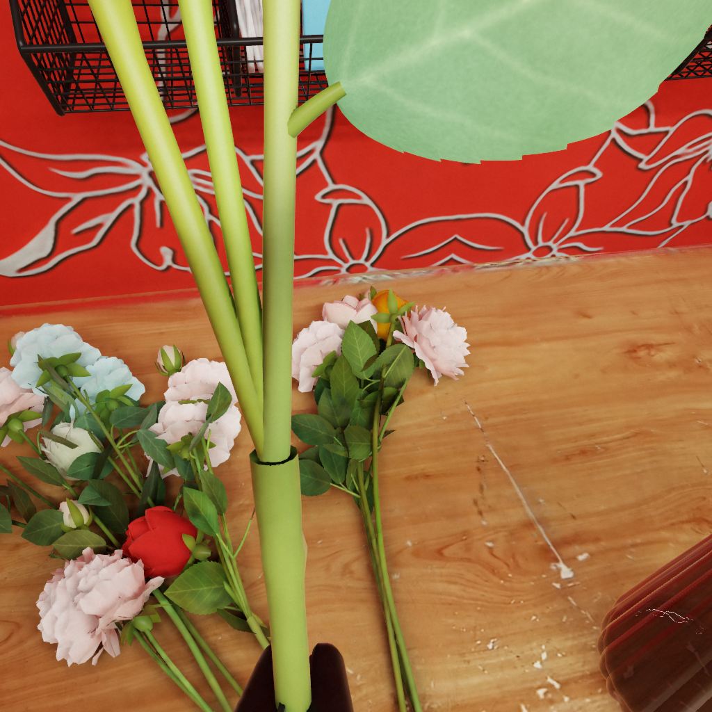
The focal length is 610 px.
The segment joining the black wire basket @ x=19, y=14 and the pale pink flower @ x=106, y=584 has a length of 33.8 centimeters.
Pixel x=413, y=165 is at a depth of 63.8 centimeters.
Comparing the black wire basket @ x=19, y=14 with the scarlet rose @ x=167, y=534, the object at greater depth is the scarlet rose.
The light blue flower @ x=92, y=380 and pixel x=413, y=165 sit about 37.7 centimeters from each other.
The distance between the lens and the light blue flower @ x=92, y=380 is 52.1 centimeters.
